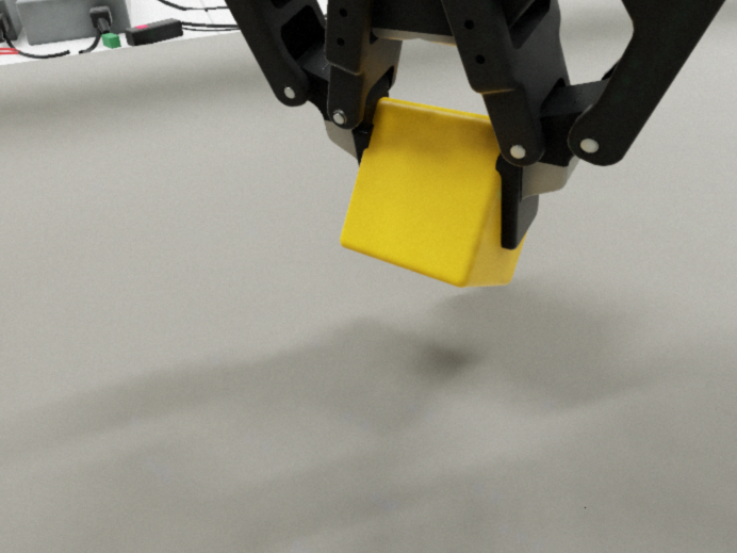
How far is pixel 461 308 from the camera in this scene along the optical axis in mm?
263

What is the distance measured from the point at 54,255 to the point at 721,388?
295mm

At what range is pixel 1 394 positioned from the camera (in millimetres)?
224

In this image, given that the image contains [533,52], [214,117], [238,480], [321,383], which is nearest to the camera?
[533,52]

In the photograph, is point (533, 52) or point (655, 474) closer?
point (533, 52)

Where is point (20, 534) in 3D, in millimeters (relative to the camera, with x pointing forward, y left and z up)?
(177, 104, -78)

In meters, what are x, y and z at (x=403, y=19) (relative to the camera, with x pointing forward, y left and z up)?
(0.165, -0.009, 0.067)

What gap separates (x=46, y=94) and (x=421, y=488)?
49.4 centimetres

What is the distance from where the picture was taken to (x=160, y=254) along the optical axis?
0.992 feet

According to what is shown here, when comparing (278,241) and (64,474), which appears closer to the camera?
(64,474)

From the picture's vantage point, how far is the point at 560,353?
0.789 ft

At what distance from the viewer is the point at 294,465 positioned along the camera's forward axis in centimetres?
19.8

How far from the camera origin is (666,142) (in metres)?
0.391

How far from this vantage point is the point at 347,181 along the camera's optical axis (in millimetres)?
361

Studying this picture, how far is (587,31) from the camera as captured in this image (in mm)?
595

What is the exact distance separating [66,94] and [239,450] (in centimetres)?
43.7

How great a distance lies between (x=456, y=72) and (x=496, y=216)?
35.3 centimetres

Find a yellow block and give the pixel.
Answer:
(412, 222)
